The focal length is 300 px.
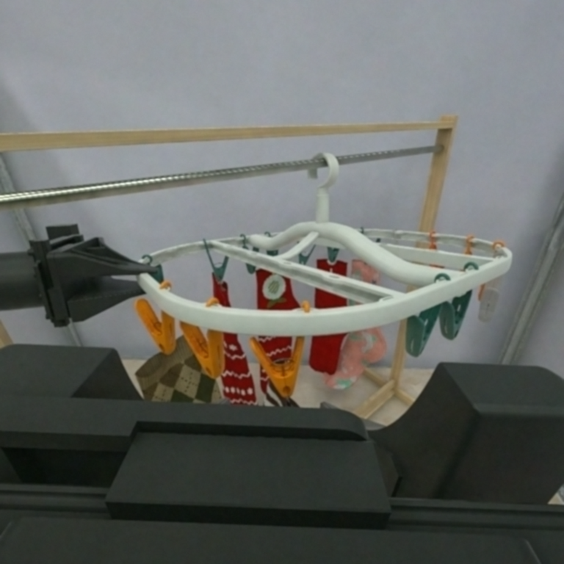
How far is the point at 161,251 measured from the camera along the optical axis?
1.240ft

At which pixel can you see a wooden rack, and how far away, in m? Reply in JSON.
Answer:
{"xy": [427, 224], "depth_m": 0.537}

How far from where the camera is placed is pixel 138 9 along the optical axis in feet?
1.731

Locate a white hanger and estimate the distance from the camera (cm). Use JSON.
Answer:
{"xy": [331, 235], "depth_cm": 33.2}

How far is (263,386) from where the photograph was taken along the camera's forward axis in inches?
25.70

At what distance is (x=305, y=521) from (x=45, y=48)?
84.7 centimetres

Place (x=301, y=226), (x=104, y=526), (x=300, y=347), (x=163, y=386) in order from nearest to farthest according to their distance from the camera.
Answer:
1. (x=104, y=526)
2. (x=300, y=347)
3. (x=163, y=386)
4. (x=301, y=226)

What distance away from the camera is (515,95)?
1.744 feet

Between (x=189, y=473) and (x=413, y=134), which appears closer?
(x=189, y=473)

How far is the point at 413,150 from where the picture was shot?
42.7 cm

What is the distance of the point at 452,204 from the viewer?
626 millimetres

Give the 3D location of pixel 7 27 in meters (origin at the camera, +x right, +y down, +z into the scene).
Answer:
(-0.515, -0.478, 0.559)

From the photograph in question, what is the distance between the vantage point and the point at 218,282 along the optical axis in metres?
0.479

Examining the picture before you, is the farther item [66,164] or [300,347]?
[66,164]

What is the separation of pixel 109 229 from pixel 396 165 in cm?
67.5

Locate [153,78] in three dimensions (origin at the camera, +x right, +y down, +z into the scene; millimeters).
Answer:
(-248, -393, 574)

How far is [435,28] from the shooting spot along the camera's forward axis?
1.642 feet

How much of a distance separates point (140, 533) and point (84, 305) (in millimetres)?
293

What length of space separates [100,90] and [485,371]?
2.559ft
